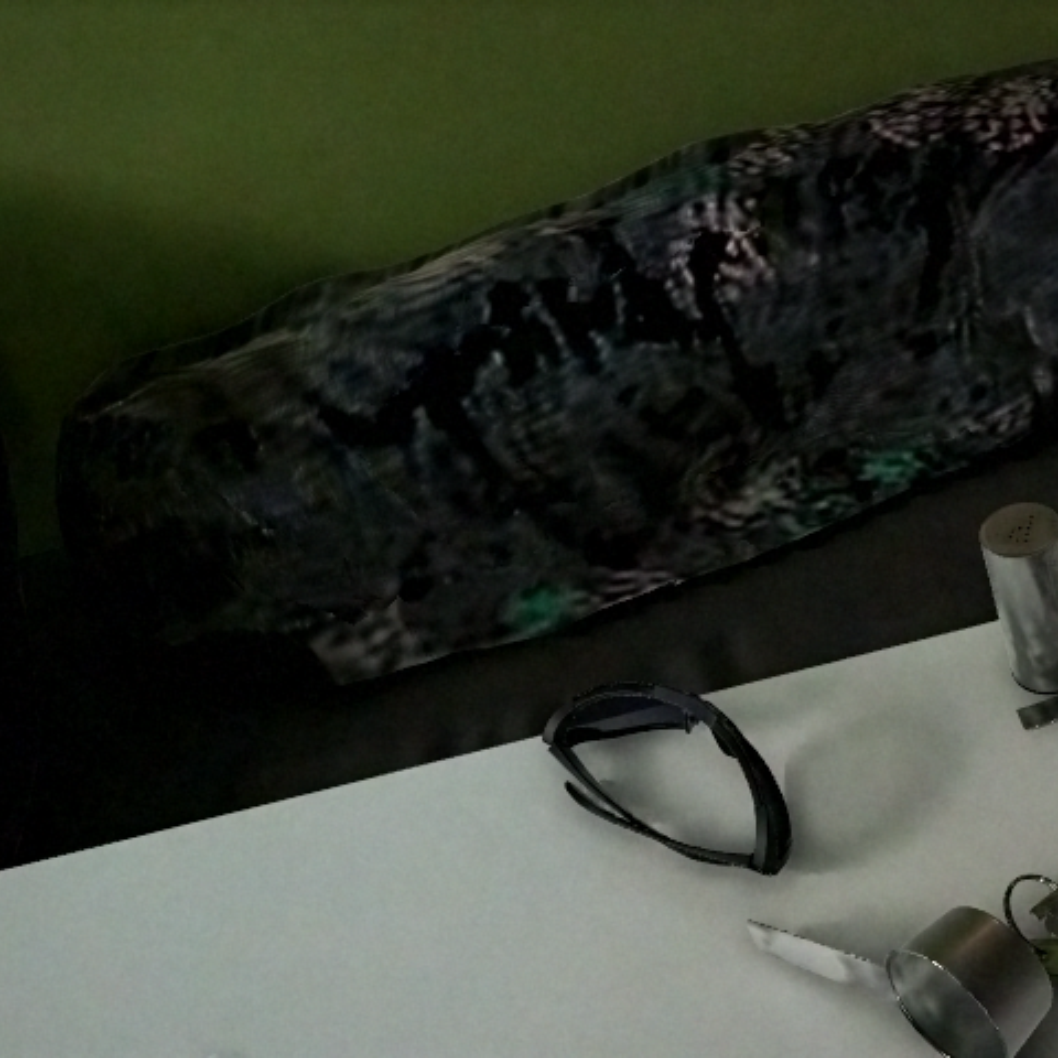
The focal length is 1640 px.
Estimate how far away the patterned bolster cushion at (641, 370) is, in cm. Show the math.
True size ≈ 27.7 cm
Opposite edges: (578, 196), (715, 570)
Size in pixels = sqrt((715 - 578)^2 + (570 - 196)^2) = 398 px
Depth = focal length * true size / size in pixels = 1640 * 27.7 / 398 = 114.1 cm
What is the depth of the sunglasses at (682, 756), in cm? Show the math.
True size ≈ 6.2 cm
Opposite edges: (646, 837), (708, 701)
Size in pixels = sqrt((708 - 646)^2 + (837 - 701)^2) = 149 px
Depth = focal length * true size / size in pixels = 1640 * 6.2 / 149 = 68.2 cm
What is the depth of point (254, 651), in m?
1.169
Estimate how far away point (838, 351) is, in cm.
110.3
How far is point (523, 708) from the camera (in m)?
1.100
